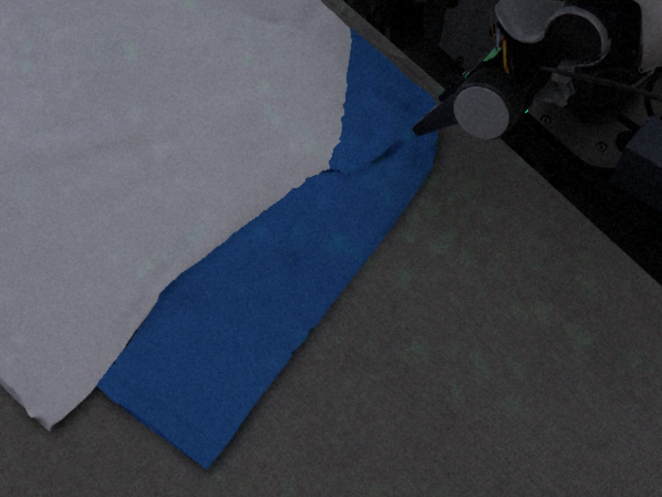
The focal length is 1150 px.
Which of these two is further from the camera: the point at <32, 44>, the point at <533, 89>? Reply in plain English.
The point at <32, 44> lies farther out.
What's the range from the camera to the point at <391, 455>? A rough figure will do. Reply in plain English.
Close to 78 cm.
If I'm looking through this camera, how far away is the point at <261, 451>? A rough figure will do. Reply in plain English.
78 cm from the camera.
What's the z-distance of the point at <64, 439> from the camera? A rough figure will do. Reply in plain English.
Depth: 79 cm.
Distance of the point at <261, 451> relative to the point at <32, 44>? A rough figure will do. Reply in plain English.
I get 38 cm.
